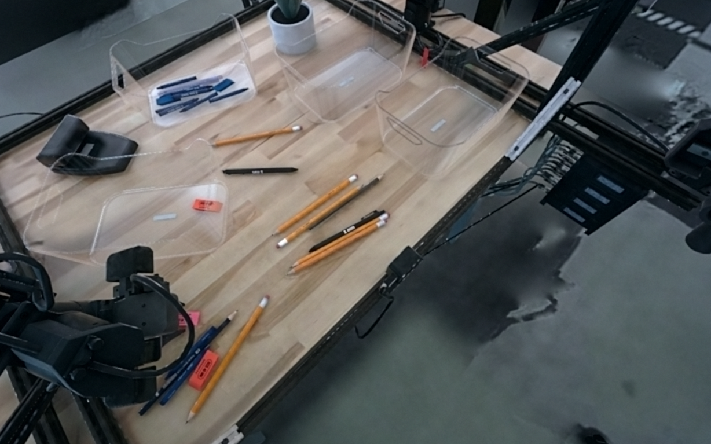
In this image, the depth of point (x=518, y=37) is roughly fifty-seven centimetres.
When the clear bin at (x=113, y=208) and the dark pencil at (x=146, y=407) are compared by camera distance, the farther is the clear bin.
The black pen at (x=243, y=171) lies at roughly sixty centimetres from the camera.
Between point (x=198, y=350) and point (x=285, y=198), the greater distance from the camera belongs to point (x=285, y=198).
The distance separating the black pen at (x=243, y=171) and the dark pencil at (x=146, y=407) is roughly thirty-nine centimetres.
The picture puts point (x=380, y=419) at a depth of one hundred sixteen centimetres.
